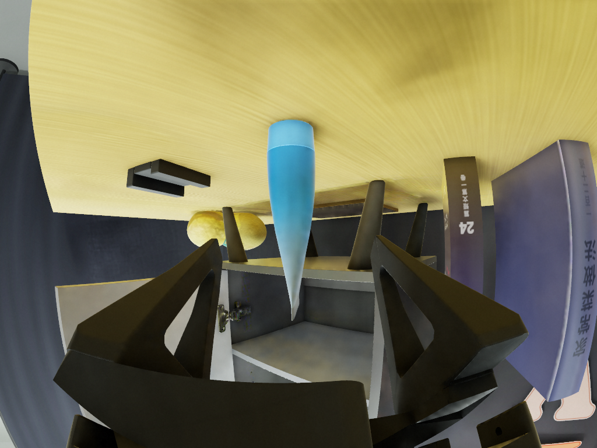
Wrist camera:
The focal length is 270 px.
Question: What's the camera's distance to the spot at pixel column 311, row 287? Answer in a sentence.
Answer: I'd say 75.0 centimetres.

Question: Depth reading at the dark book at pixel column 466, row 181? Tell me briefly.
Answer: 22.7 centimetres or so.

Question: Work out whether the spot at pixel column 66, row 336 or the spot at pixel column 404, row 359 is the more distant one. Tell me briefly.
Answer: Looks like the spot at pixel column 66, row 336.

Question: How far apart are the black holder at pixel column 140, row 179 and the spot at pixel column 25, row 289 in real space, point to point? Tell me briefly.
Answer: 114.5 centimetres

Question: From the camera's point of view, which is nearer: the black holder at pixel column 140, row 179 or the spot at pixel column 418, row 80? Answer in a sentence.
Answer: The spot at pixel column 418, row 80 is closest.

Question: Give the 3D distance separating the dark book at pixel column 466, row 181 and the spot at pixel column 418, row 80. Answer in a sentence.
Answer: That's roughly 15.6 centimetres.

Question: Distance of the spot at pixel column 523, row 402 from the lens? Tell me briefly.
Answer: About 3.2 centimetres from the camera.

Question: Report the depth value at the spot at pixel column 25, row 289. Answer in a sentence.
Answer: The camera is 68.5 centimetres from the spot at pixel column 25, row 289.

